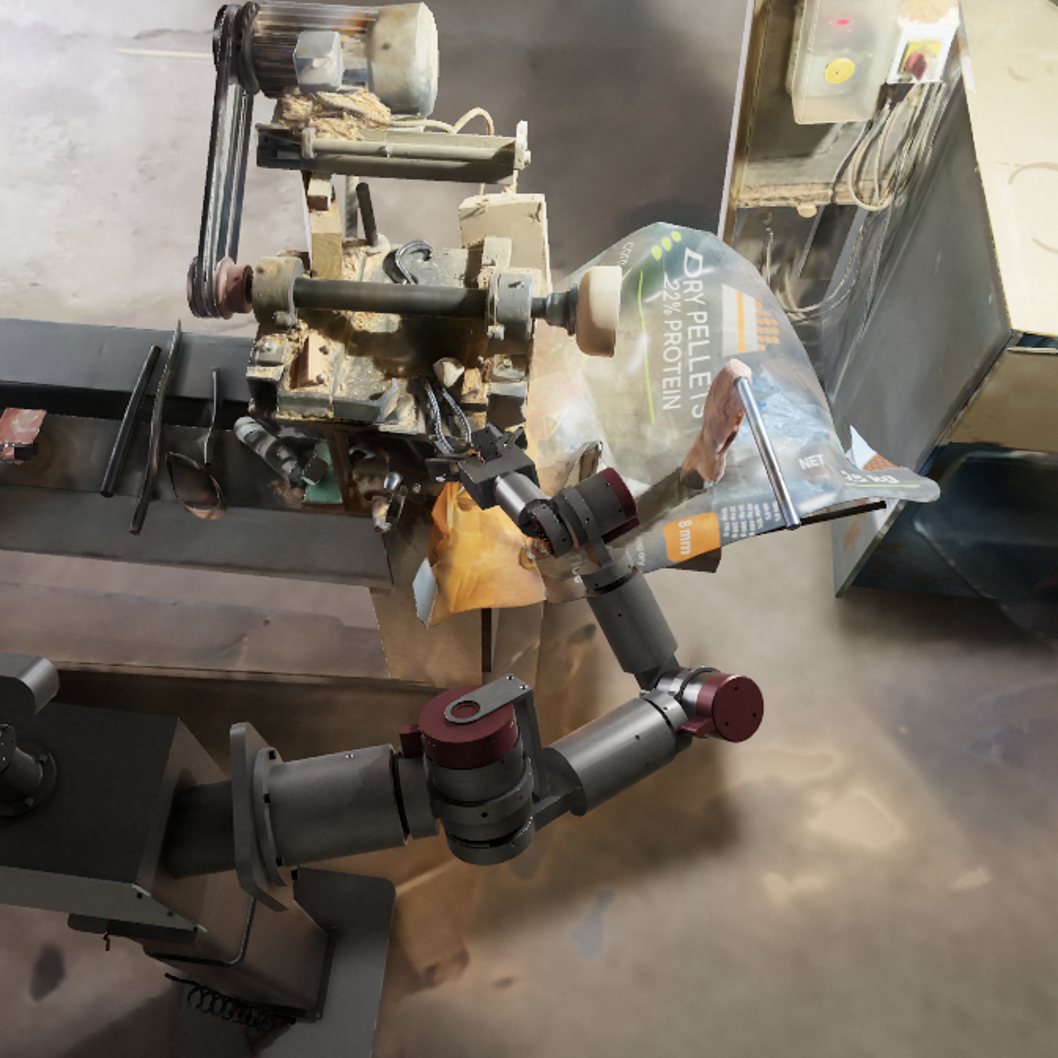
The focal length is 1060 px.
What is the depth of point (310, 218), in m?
1.583
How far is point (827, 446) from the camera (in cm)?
171.9
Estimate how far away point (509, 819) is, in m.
1.047
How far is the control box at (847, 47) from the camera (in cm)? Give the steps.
Actual span ≈ 16.8 cm
Edge pixels: (800, 40), (893, 54)
Apparent span = sqrt((893 - 800)^2 + (54 - 40)^2) = 94 px
Distance from the camera = focal length * actual span / apparent span = 1060 * 16.8 / 94 = 189.4 cm
